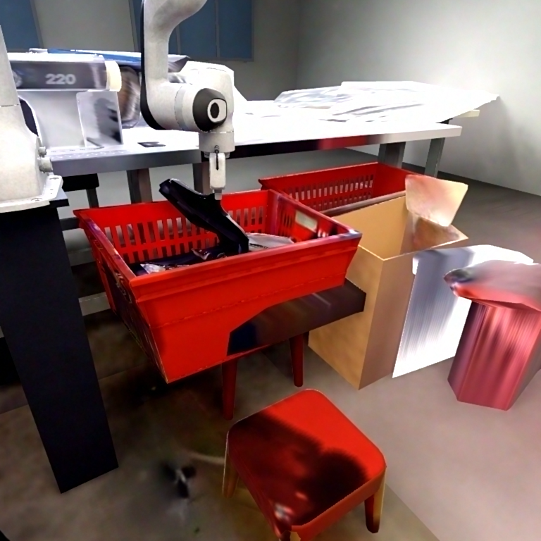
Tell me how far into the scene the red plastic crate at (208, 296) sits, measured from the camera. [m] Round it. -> About 0.88 meters from the camera.
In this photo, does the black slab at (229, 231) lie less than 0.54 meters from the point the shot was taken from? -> No
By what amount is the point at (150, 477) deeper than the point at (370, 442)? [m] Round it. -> About 0.16 meters.
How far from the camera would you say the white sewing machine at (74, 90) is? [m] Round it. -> About 1.01 meters.
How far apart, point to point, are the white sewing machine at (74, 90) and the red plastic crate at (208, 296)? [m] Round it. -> Approximately 0.66 meters.
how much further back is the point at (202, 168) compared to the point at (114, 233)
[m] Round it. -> Around 0.25 meters, I think.
